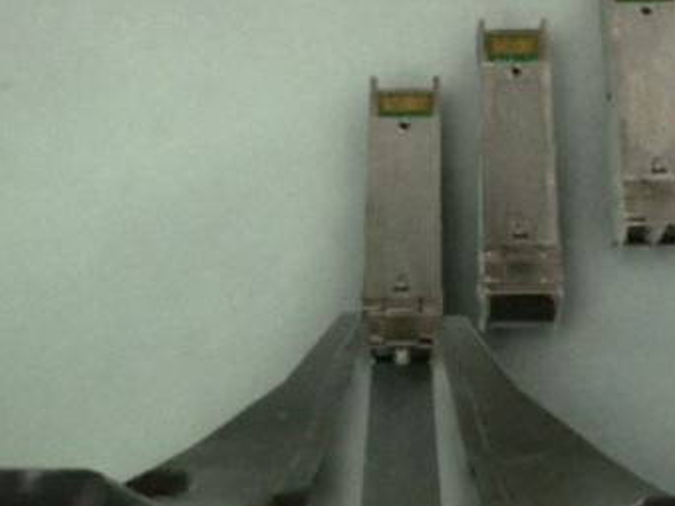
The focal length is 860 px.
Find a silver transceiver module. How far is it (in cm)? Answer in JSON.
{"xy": [407, 189], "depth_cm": 15.6}
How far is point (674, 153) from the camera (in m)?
0.156
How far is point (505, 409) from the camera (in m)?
0.100
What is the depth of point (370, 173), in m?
0.158
